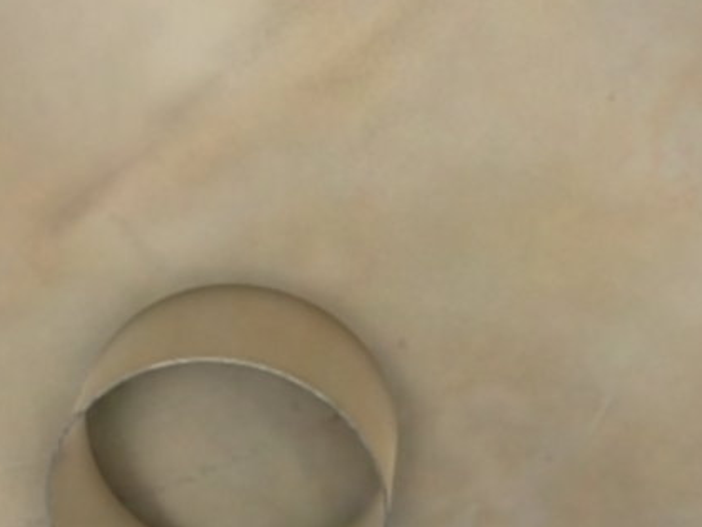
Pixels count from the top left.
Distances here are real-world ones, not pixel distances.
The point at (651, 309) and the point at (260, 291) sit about 8.3 centimetres from each other.
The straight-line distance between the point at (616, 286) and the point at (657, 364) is 2.1 centimetres.
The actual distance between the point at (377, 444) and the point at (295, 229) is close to 4.8 centimetres.
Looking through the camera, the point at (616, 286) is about 23.9 centimetres away.
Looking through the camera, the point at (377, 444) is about 22.0 centimetres away.
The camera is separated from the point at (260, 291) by 23.9 centimetres.
